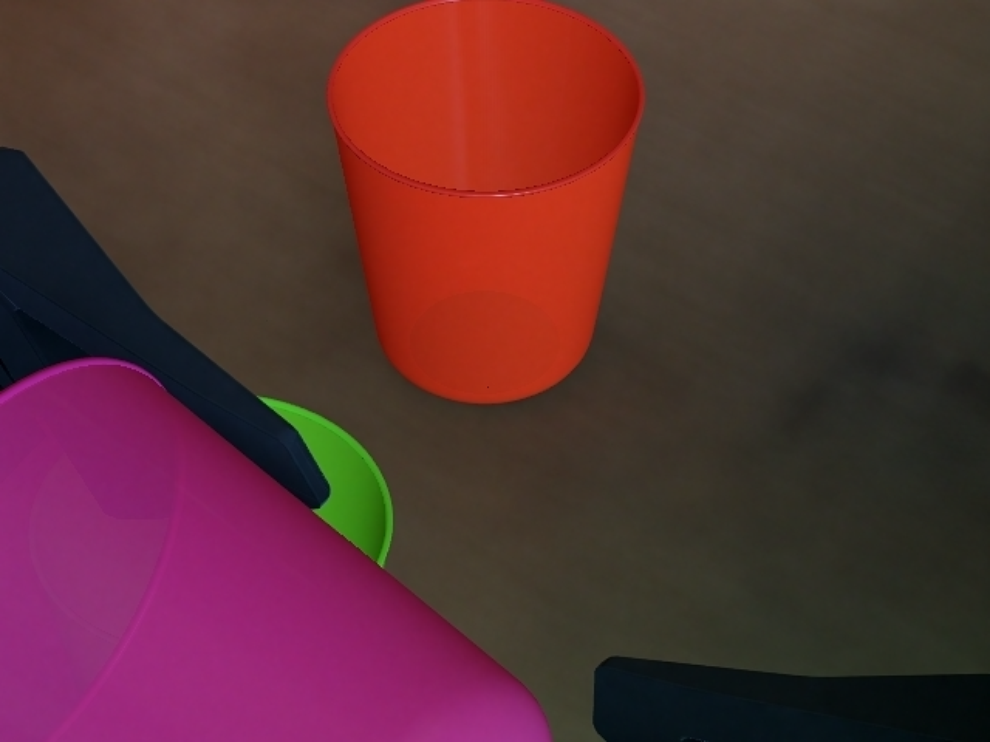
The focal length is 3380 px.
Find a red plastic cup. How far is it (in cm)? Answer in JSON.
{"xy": [537, 164], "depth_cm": 87.2}
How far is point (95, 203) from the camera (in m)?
0.92
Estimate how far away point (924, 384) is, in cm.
86.5
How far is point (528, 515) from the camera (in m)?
0.83
